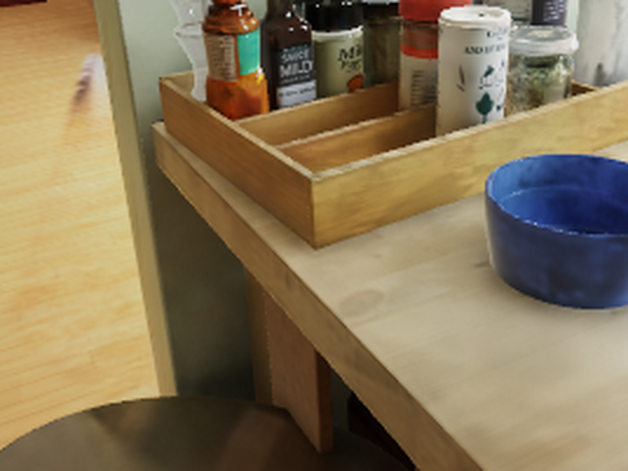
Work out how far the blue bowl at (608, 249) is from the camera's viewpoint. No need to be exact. 39 cm.
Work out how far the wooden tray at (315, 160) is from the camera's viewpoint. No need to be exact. 53 cm.
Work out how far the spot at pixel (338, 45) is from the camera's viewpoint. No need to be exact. 59 cm.
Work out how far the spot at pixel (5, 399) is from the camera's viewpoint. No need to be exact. 173 cm.
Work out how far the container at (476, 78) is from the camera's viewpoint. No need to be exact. 52 cm.
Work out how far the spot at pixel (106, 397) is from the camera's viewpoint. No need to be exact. 173 cm.
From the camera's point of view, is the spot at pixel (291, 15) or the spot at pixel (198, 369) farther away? The spot at pixel (198, 369).
